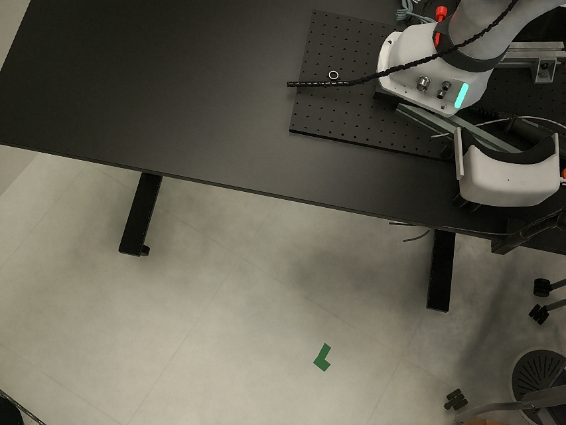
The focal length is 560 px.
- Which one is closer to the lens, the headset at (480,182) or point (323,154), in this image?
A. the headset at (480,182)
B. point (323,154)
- A. the headset at (480,182)
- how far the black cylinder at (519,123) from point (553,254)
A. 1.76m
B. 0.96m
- B. 0.96m
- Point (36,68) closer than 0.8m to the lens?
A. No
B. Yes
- A. No
